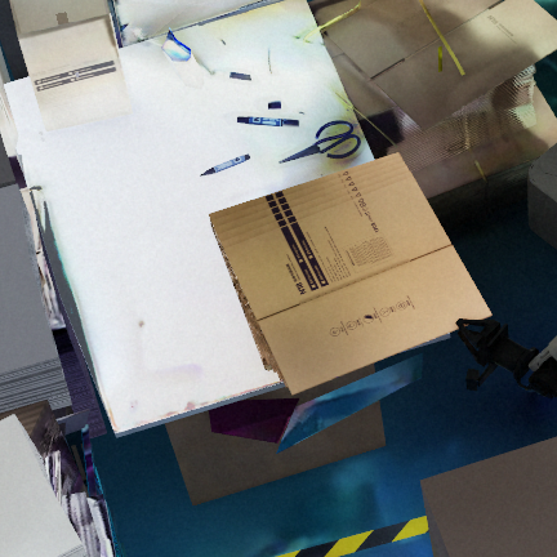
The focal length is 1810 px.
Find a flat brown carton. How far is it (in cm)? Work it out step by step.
Location: (284, 264)
Opposite edges: (258, 322), (451, 245)
Apparent span = √((451 - 258)² + (322 - 245)²) = 208 px
Actual span ≈ 43.8 cm
Depth = focal length · actual span / apparent span = 1810 · 43.8 / 208 = 381.1 cm
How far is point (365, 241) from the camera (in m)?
3.808
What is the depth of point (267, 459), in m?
4.019
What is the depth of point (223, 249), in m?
3.839
